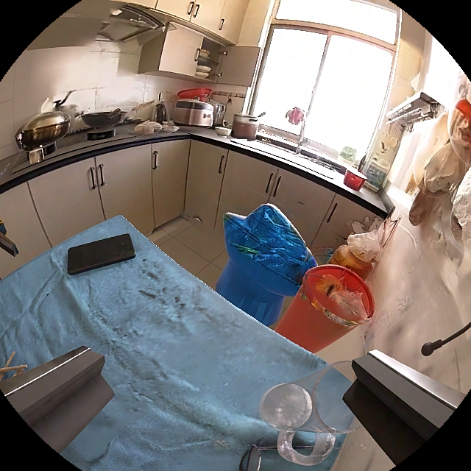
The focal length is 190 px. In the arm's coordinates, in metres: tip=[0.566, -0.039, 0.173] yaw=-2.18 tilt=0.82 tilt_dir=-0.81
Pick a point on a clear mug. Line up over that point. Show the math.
Clear mug: at (321, 413)
Where the gripper would land: (199, 398)
Offset right in the image ≈ 0.165 m
Offset up in the image ≈ -0.039 m
Image right, in the arm's axes = (cos(yaw), sin(yaw)) = (cos(-2.18), sin(-2.18)) = (-0.572, -0.820)
Image up, in the arm's axes = (-sin(yaw), cos(yaw)) = (0.820, -0.572)
Move = offset right × image right + offset up × image up = 0.165 × (-0.572, -0.820) + (-0.039) × (0.820, -0.572) = (-0.126, -0.113) m
New position = tip + move = (0.566, -0.039) + (-0.126, -0.113) = (0.440, -0.152) m
Distance to move = √((-0.126)² + (-0.113)²) = 0.169 m
Lined up already (within 0.02 m)? 0.169 ≥ 0.02, so no
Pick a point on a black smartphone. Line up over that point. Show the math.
Black smartphone: at (108, 246)
Where the gripper would land: (199, 398)
Offset right in the image ≈ -0.240 m
Offset up in the image ≈ 0.259 m
Image right, in the arm's axes = (cos(yaw), sin(yaw)) = (cos(-2.18), sin(-2.18)) = (-0.572, -0.820)
Image up, in the arm's axes = (-sin(yaw), cos(yaw)) = (0.820, -0.572)
Move = offset right × image right + offset up × image up = -0.240 × (-0.572, -0.820) + 0.259 × (0.820, -0.572) = (0.350, 0.049) m
New position = tip + move = (0.566, -0.039) + (0.350, 0.049) = (0.916, 0.010) m
Distance to move = √(0.350² + 0.049²) = 0.353 m
Lined up already (within 0.02 m)? 0.353 ≥ 0.02, so no
